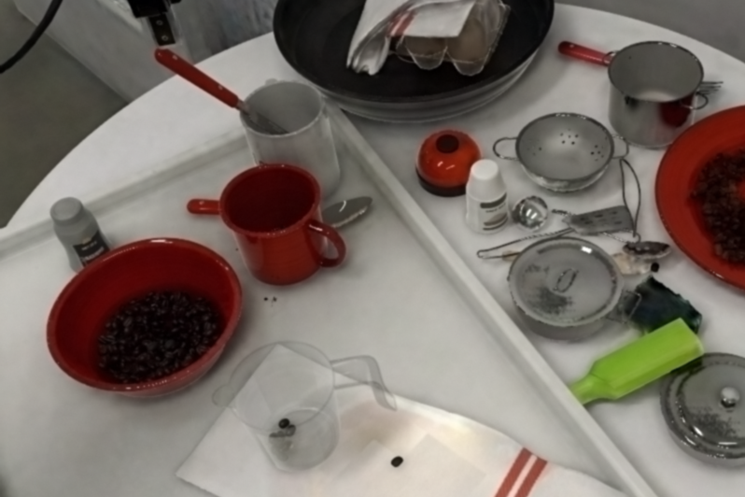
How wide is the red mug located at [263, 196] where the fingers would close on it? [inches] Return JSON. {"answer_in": 3.3}
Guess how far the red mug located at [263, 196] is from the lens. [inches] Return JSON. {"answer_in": 36.8}
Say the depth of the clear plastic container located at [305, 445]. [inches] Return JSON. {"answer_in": 29.9}
